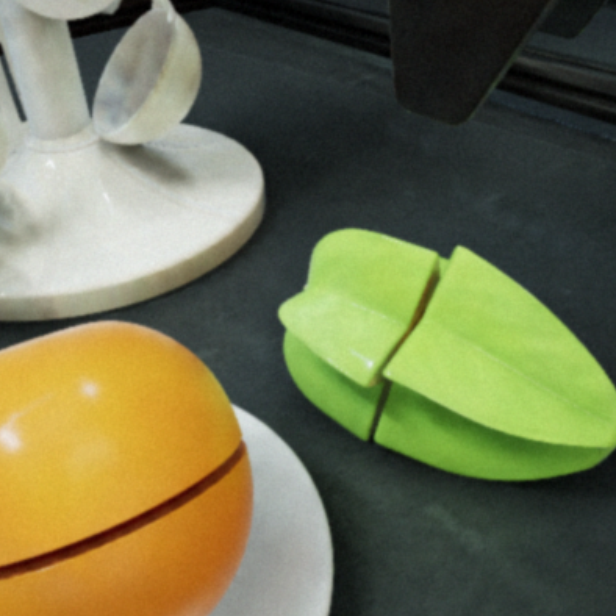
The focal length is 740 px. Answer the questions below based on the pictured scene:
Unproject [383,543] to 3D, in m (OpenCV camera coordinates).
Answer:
(0.016, 0.048, 0.156)

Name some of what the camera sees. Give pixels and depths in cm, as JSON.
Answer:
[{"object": "toy ladle", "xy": [139, 71], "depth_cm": 26.6}, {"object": "green toy food", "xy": [526, 391], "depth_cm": 15.3}]

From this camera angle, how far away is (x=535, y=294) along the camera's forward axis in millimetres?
226

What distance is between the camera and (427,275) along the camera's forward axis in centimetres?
15.9

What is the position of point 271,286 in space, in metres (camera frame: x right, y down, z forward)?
(-0.012, -0.007, 0.234)

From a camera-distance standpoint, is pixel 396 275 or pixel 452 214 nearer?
pixel 396 275

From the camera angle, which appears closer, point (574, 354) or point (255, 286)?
point (574, 354)

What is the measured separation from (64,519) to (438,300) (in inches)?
3.51

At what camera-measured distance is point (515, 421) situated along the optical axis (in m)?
0.148

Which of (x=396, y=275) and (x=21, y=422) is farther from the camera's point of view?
(x=396, y=275)

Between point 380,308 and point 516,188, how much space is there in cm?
14.1

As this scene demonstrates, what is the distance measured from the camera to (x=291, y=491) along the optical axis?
0.154 meters

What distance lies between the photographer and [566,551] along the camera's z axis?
15.4 centimetres

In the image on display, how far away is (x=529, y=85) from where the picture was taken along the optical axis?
356mm

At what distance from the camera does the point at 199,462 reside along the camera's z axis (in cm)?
11.0

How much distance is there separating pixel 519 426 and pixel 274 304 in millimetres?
97

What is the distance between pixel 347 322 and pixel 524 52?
25.0 centimetres

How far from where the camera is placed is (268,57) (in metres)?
0.431
